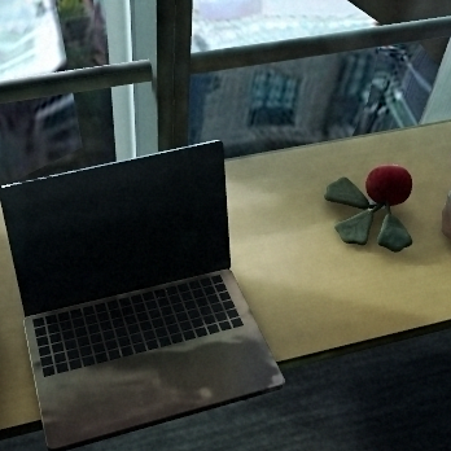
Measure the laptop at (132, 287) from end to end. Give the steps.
Physical size ≈ 37.4 cm
Endpoints: (100, 164), (167, 421)
Size in pixels = √((167 - 100)² + (421 - 164)²) = 266 px
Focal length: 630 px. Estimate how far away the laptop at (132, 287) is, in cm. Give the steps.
Distance from the camera = focal length · physical size / size in pixels = 630 · 37.4 / 266 = 88.6 cm
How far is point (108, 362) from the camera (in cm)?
89.8
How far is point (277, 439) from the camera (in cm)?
163.7
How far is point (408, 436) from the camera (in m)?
1.649
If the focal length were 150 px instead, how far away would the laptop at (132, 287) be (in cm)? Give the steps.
Distance from the camera = focal length · physical size / size in pixels = 150 · 37.4 / 266 = 21.1 cm
